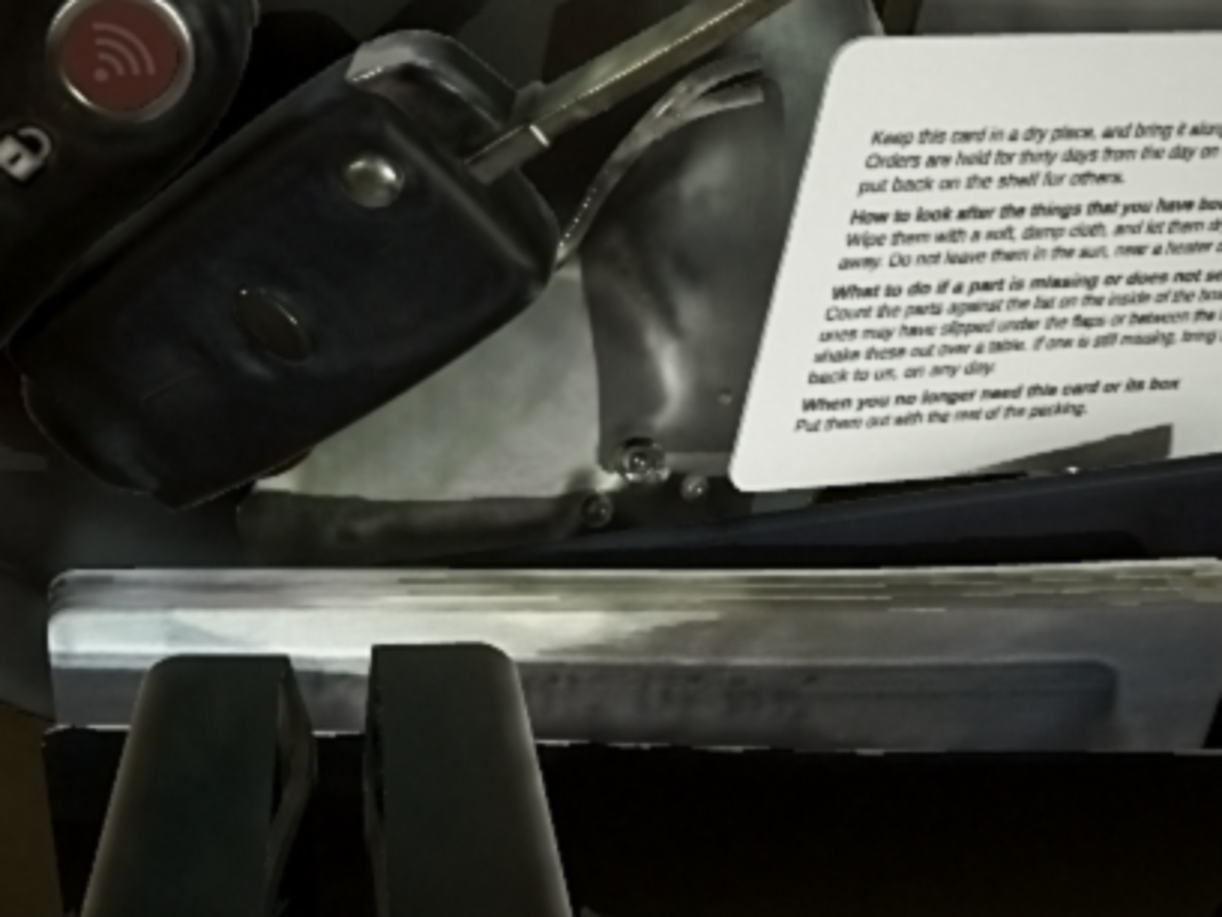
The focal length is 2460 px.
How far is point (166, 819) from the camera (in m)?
0.093
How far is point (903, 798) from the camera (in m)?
0.247
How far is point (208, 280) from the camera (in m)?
0.256
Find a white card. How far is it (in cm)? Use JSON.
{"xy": [989, 331], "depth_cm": 25.8}
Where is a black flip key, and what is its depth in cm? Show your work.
Location: (163, 340)
Opposite edges: (349, 54), (527, 308)
Apparent size = √((527 − 349)² + (308 − 54)²) = 310 px
Physical size ≈ 3.2 cm
Depth = focal length × physical size ÷ apparent size = 2460 × 3.2 ÷ 310 = 25.4 cm
